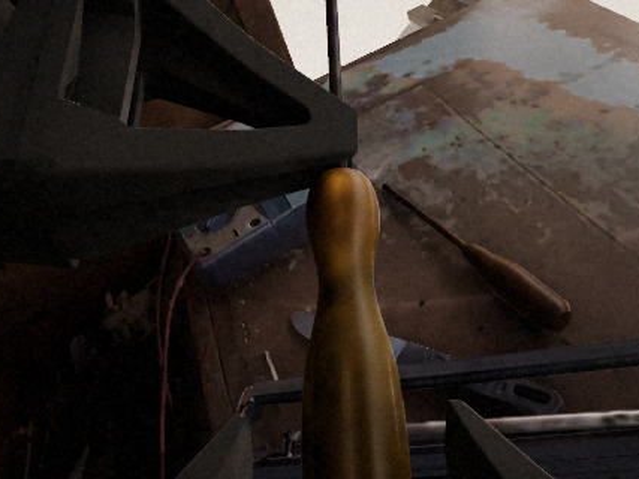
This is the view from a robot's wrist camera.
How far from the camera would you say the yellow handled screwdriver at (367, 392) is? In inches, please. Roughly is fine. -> 4 in
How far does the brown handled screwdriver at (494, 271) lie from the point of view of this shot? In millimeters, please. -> 306 mm
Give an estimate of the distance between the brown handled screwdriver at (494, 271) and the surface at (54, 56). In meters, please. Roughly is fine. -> 0.26 m
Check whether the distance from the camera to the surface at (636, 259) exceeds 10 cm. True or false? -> True
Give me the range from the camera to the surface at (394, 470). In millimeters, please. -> 108 mm
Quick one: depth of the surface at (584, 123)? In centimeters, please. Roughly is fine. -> 41 cm
